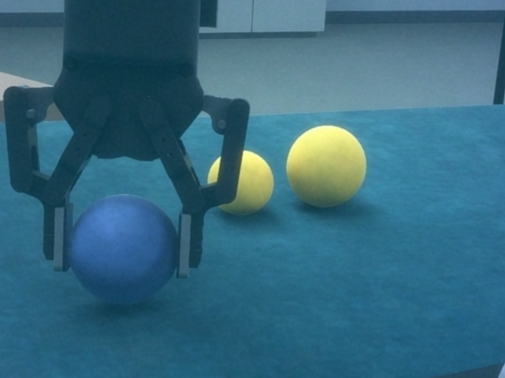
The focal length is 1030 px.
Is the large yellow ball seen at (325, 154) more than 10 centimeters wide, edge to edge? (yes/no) no
